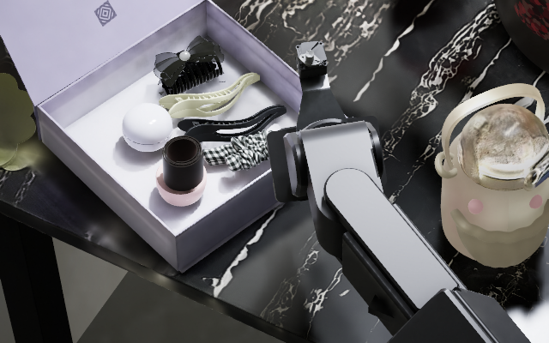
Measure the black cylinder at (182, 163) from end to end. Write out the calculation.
Actual span ≈ 5.5 cm
Edge pixels: (181, 135), (184, 191)
Span in pixels = sqrt((184 - 181)^2 + (191 - 135)^2) = 56 px
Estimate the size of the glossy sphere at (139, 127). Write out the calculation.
Actual span ≈ 5.1 cm
Edge pixels: (121, 127), (172, 127)
Span in pixels = 172 - 121 = 51 px
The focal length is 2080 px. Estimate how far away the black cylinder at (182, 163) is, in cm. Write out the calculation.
Depth = focal length * actual span / span in pixels = 2080 * 5.5 / 56 = 204.3 cm
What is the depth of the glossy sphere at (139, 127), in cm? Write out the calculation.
Depth = focal length * actual span / span in pixels = 2080 * 5.1 / 51 = 208.0 cm
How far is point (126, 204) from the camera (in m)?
2.05
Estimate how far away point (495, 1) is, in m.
2.24
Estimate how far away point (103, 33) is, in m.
2.12
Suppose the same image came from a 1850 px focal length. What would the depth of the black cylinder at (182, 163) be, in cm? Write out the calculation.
Depth = focal length * actual span / span in pixels = 1850 * 5.5 / 56 = 181.7 cm
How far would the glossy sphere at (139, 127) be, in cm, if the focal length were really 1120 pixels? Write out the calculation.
Depth = focal length * actual span / span in pixels = 1120 * 5.1 / 51 = 112.0 cm
